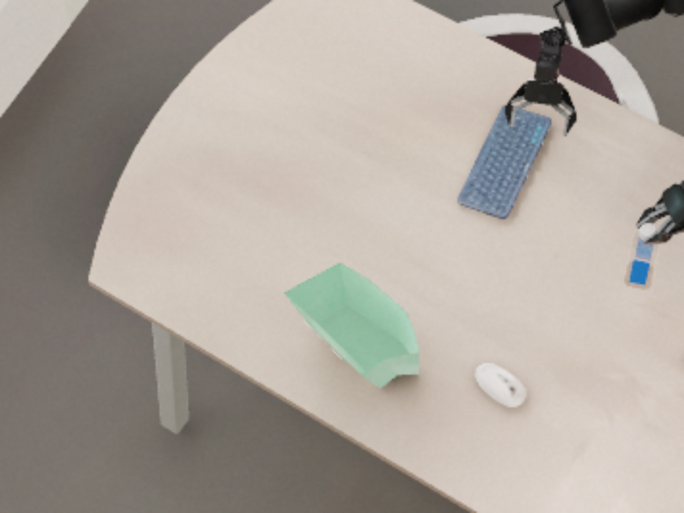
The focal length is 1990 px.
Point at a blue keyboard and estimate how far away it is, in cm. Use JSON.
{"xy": [512, 164], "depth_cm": 441.4}
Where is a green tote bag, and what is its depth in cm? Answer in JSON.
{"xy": [352, 310], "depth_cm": 431.0}
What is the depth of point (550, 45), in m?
4.15
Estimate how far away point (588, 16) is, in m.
4.14
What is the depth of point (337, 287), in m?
4.19
